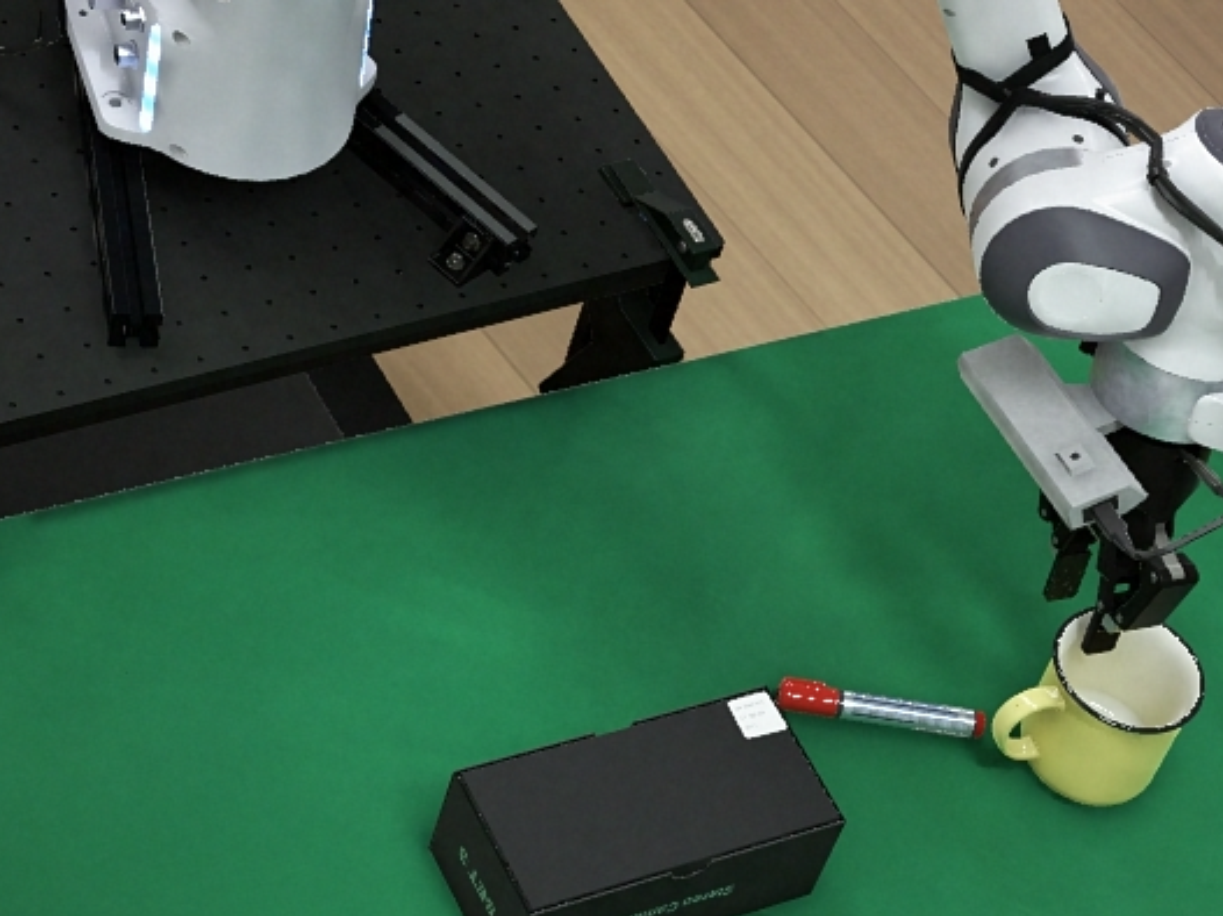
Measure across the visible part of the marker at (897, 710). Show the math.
True size: about 13.1 cm
Edges: (776, 692), (985, 724)
Size in the image = sqrt((985 - 776)^2 + (724 - 692)^2) = 211 px
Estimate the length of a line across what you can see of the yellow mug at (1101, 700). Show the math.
True size: about 8.9 cm
Edges: (1049, 662), (1169, 750)
Size in the image = sqrt((1169 - 1049)^2 + (750 - 662)^2) = 149 px
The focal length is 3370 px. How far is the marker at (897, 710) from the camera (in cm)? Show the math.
Distance = focal length * true size / size in the image = 3370 * 13.1 / 211 = 209.2 cm
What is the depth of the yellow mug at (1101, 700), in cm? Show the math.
Distance = focal length * true size / size in the image = 3370 * 8.9 / 149 = 201.3 cm
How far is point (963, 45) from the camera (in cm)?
183.1
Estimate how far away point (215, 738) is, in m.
1.901
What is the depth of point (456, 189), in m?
2.124
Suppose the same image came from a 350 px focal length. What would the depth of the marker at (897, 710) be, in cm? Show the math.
Distance = focal length * true size / size in the image = 350 * 13.1 / 211 = 21.7 cm
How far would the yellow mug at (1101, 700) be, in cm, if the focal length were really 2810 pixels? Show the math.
Distance = focal length * true size / size in the image = 2810 * 8.9 / 149 = 167.8 cm
